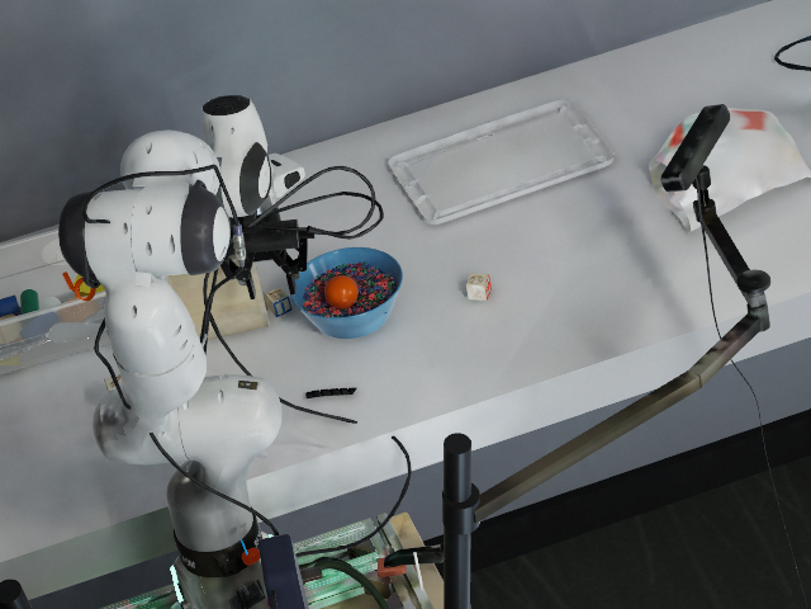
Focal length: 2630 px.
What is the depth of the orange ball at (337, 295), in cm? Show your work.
Real size ≈ 5.1 cm
Edges: (329, 304), (353, 280)
Size in pixels = √((353 − 329)² + (304 − 280)²) = 34 px
Depth = focal length × real size / size in pixels = 2630 × 5.1 / 34 = 394.5 cm
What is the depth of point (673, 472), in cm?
514.7
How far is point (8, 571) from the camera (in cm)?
378.2
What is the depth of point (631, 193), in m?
4.23
